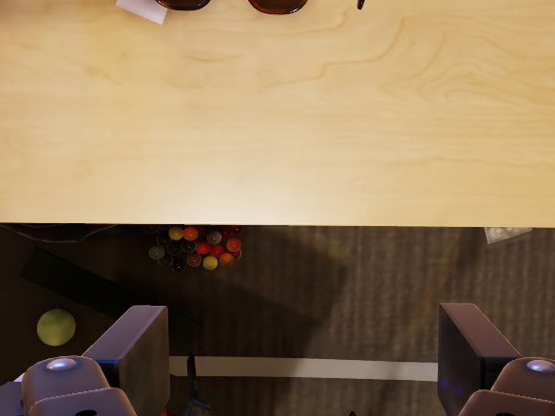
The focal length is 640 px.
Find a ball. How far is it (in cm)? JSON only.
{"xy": [57, 330], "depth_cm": 115.3}
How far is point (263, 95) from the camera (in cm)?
50.2
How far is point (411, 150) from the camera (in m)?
0.54
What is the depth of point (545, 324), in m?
1.46
